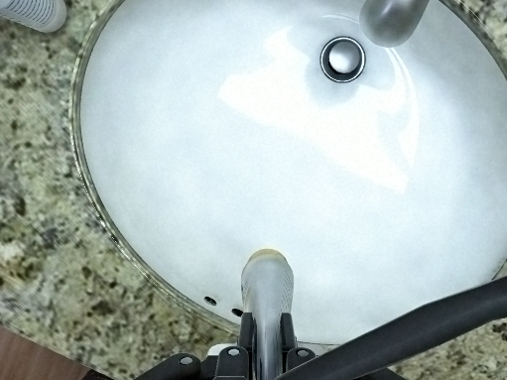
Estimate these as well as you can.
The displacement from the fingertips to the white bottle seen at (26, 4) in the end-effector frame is 170 millimeters to the left, 192 millimeters up and 99 millimeters forward.
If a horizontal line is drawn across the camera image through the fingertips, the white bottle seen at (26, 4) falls above it.
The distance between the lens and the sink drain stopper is 483 millimeters.
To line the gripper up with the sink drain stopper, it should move 92 millimeters to the right and 191 millimeters up.
